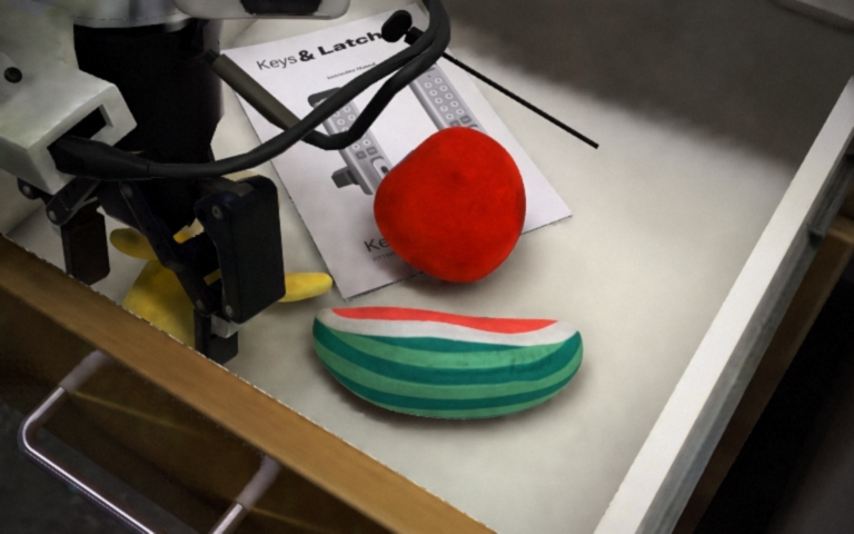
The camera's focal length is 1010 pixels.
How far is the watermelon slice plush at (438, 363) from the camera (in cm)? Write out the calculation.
Physical span: about 12.7 cm
Edge pixels: (317, 354), (574, 375)
Span in pixels = sqrt((574 - 317)^2 + (375 - 354)^2) = 258 px
Depth = focal length * physical span / span in pixels = 1010 * 12.7 / 258 = 49.7 cm
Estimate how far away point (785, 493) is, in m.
1.20
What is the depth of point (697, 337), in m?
0.54
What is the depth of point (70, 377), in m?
0.43
